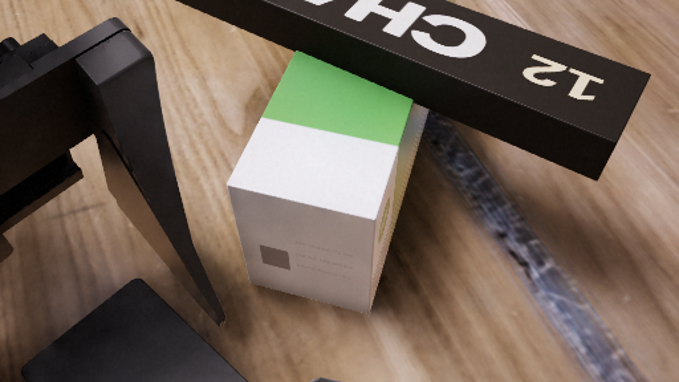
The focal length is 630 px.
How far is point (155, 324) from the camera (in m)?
0.270
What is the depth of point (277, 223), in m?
0.245
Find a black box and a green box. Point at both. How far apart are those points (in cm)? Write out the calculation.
Black box: pixel (470, 85), depth ≈ 23.9 cm
Green box: pixel (332, 236), depth ≈ 24.1 cm
Difference in the image plane ≈ 7.8 cm
Depth difference = 24.1 - 23.9 = 0.2 cm
Distance = √(difference in the image plane² + depth difference²) = √(7.8² + 0.2²) = 7.8 cm
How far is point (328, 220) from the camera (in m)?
0.233
